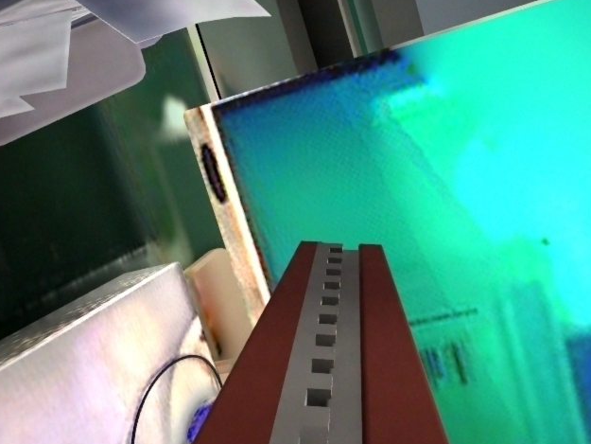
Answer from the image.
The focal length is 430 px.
- In your own frame, how far and which ways do you need to move to touch pixel x=508, y=382? (in cm) No need to be exact. Answer in a sentence.
- The end effector reaches pixel x=508, y=382 with its fingertips after moving 12cm right, 18cm down and 22cm forward.
- What's the fingertip-to-target distance if the target is pixel x=428, y=58? (in cm) No need to be exact. Answer in a sentence.
- The distance separating pixel x=428, y=58 from the fingertips is 25cm.
